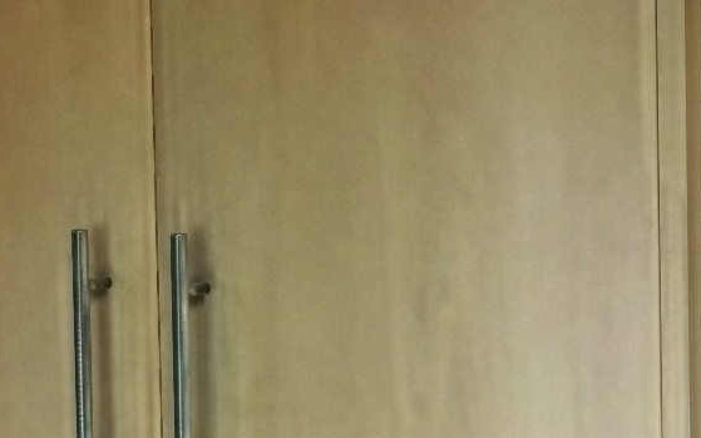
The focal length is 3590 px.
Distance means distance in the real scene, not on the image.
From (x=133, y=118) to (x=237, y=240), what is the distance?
12.0cm

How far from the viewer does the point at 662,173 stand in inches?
83.36

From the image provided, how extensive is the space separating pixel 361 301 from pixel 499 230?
4.79 inches

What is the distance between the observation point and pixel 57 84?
2436 mm

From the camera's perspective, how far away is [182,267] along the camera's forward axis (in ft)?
7.661

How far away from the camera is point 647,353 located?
2.135m

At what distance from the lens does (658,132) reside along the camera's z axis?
2.117 meters

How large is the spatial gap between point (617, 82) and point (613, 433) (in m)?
0.210

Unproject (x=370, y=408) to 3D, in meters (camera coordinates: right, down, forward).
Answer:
(0.013, 0.120, 2.277)

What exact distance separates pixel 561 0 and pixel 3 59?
0.479 metres

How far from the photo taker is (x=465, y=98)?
220.9 cm

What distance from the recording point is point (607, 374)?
2.155m

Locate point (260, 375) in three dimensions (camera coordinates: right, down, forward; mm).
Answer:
(-59, 102, 2335)

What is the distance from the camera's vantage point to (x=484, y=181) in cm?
220.4
